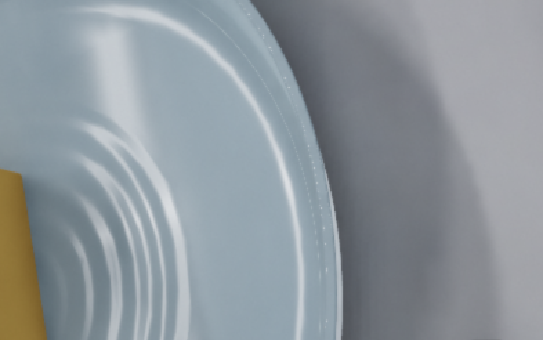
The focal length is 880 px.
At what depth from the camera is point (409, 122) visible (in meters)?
0.169

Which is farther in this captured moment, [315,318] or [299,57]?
[299,57]

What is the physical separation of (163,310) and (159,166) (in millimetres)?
30

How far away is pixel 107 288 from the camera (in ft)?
0.626

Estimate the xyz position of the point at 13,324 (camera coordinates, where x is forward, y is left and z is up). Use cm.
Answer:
(18.9, 5.4, -3.2)

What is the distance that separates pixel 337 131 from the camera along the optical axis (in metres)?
0.176

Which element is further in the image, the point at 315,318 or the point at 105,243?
the point at 105,243

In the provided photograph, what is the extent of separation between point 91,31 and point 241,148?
0.054m

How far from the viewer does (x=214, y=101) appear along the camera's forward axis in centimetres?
18.6

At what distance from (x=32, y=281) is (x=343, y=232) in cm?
7.3

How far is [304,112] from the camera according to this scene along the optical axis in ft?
0.499

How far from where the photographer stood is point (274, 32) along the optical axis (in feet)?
0.622

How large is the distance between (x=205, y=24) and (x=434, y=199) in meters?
0.064

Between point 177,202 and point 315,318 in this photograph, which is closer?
point 315,318

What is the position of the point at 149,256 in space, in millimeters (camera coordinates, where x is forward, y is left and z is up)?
(187, 25, -18)

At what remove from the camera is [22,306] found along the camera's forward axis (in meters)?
0.193

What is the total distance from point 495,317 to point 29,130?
118 mm

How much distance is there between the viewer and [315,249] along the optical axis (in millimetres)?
166

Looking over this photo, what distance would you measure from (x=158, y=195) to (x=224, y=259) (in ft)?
0.074

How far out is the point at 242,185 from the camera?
17.8 cm

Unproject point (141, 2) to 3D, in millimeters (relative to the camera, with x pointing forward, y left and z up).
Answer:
(202, 30, 38)
